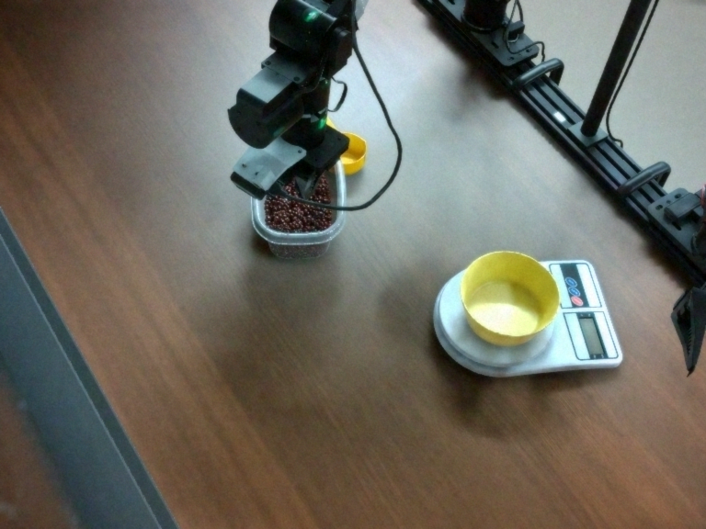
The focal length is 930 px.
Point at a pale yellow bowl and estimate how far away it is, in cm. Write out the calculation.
Position in the image: (523, 309)
Endpoints: (469, 325), (546, 267)
Apparent span = √((546 - 469)² + (325 - 267)²) = 96 px
Real span ≈ 11.8 cm
Depth = focal length · real span / apparent span = 930 · 11.8 / 96 = 114.3 cm
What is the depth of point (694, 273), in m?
1.215
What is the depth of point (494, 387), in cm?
112.8
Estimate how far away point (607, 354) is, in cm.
113.8
